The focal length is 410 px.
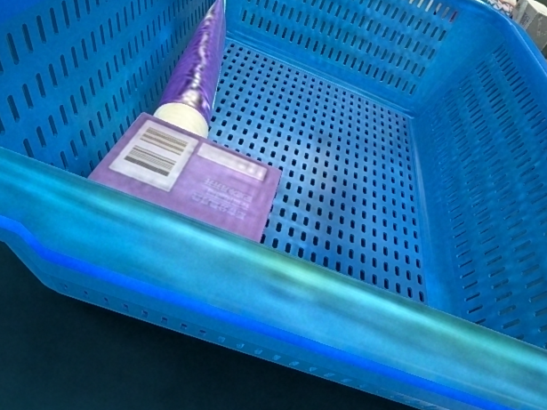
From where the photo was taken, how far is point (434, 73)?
36.0 cm

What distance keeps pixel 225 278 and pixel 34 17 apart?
114 millimetres

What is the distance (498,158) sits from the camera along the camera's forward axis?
0.253 meters

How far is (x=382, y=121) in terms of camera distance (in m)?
0.351

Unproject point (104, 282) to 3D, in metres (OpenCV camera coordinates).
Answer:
(-0.030, 0.014, 0.075)

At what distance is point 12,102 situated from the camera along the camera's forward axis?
0.134 metres

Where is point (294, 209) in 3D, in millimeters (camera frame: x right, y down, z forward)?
(13, 3, 244)

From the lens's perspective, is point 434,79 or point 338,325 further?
point 434,79

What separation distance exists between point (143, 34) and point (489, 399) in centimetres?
21.6

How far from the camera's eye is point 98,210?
3.13 inches

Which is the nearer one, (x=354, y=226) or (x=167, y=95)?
(x=167, y=95)

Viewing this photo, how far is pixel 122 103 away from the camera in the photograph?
8.16 inches

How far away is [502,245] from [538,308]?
0.043 metres

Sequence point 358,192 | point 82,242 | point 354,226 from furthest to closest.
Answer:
point 358,192, point 354,226, point 82,242

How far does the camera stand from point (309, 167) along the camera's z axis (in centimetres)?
27.5

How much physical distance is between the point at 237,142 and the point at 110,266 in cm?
20.0

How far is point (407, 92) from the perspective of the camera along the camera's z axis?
37.1 centimetres
